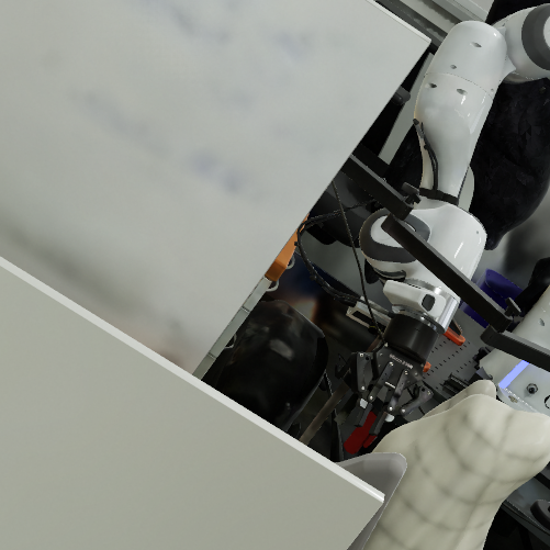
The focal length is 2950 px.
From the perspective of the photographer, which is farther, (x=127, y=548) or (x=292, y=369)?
(x=292, y=369)

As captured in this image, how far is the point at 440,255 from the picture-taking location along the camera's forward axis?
4.204 meters

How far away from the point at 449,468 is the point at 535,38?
0.965 m

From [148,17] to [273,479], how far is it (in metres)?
1.503

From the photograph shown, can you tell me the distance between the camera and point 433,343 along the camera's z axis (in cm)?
431.1

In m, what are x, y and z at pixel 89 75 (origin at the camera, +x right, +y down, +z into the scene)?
(-0.252, -0.271, 4.001)

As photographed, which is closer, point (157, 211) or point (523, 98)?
point (157, 211)

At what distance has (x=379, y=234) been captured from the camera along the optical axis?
434.5 cm

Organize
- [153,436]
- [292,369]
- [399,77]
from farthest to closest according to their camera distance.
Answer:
[292,369], [399,77], [153,436]

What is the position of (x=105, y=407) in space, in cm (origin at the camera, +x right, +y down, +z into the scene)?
(-14.7, 11.5, 255.9)

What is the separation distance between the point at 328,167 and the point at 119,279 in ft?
1.113

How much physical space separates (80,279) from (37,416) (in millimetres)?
1543

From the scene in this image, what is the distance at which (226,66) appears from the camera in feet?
13.046

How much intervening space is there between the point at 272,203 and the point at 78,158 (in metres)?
0.274

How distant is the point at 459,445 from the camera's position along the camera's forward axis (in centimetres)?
366.7

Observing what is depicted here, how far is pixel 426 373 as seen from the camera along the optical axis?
4.595m

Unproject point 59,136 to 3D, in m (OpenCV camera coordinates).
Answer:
(-0.295, -0.190, 4.036)

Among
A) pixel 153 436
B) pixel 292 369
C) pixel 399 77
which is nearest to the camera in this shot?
pixel 153 436

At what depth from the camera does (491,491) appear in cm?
367.0

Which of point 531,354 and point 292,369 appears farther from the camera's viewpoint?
point 292,369

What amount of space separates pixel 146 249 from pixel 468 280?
1.528 feet

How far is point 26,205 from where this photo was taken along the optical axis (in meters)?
4.076

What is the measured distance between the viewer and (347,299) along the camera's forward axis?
4377 millimetres
